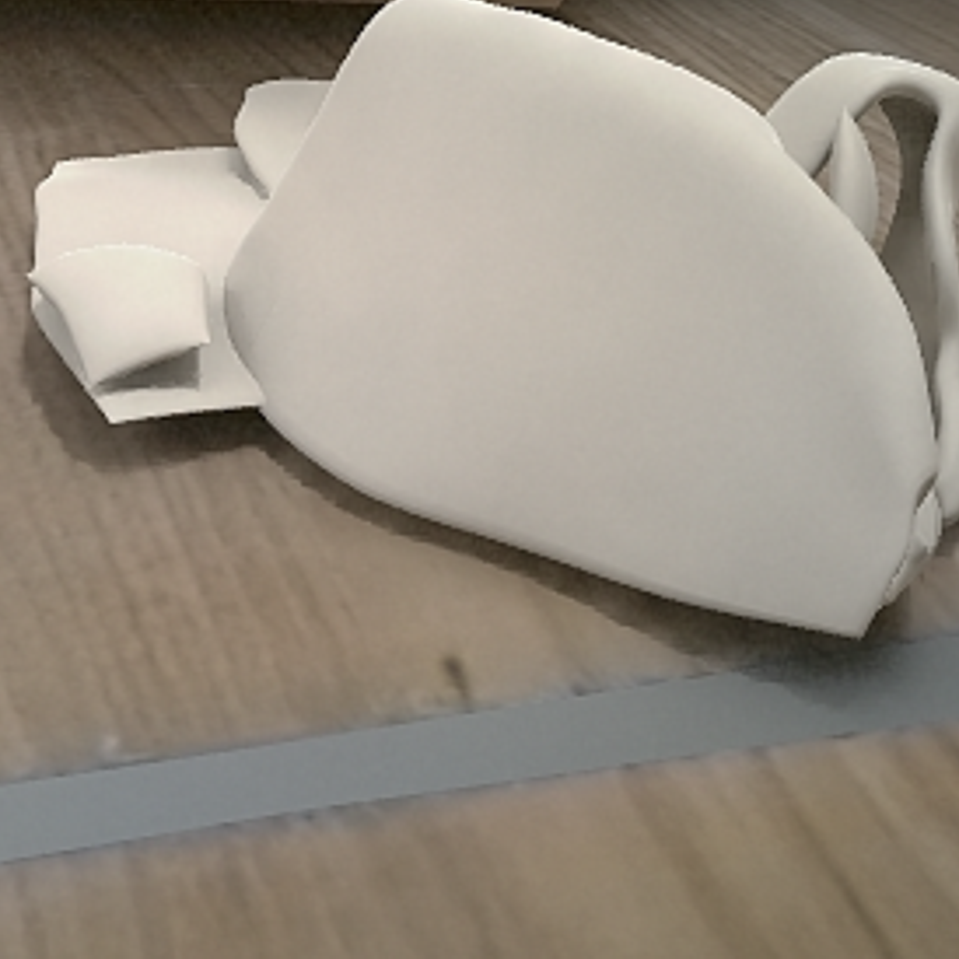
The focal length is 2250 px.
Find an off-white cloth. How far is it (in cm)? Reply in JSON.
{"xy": [635, 257], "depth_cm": 33.3}
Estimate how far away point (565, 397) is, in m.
0.34
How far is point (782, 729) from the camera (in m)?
0.30
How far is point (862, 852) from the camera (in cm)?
27.3
